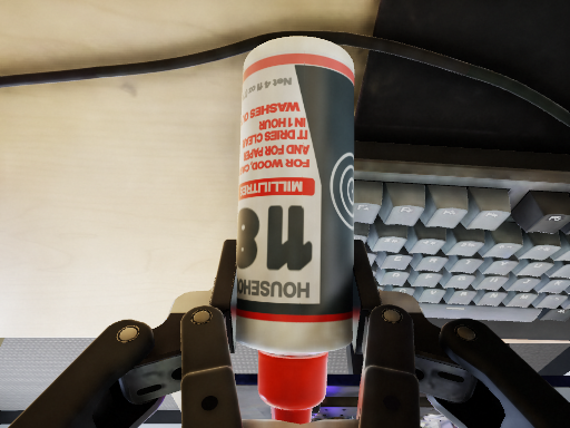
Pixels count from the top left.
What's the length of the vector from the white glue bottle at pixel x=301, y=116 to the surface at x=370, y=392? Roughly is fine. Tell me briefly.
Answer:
Best guess: 8 centimeters.
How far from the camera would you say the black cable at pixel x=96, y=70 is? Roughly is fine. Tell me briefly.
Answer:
Approximately 16 centimeters.
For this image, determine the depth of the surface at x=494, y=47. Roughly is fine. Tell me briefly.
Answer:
Looks like 16 centimeters.
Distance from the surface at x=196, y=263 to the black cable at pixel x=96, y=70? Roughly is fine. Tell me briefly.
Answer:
Best guess: 15 centimeters.
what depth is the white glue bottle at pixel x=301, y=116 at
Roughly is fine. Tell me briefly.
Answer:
12 centimeters or so.
